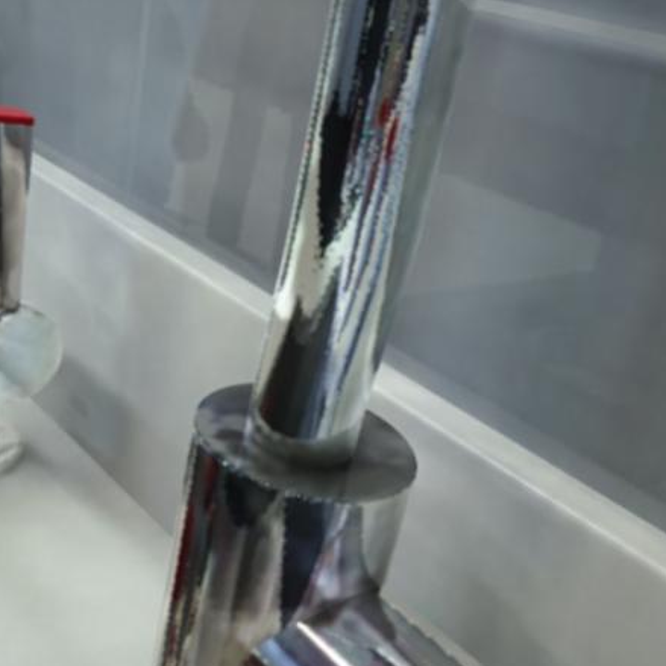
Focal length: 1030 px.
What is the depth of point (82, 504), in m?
0.398
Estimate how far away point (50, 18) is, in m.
0.435
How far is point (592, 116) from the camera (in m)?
0.235
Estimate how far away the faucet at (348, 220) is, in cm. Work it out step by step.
Real size ≈ 2.7 cm
Opposite edges: (293, 207), (419, 237)
Apparent size = √((419 − 293)² + (237 − 207)²) = 130 px
Depth = focal length × real size / apparent size = 1030 × 2.7 / 130 = 21.4 cm
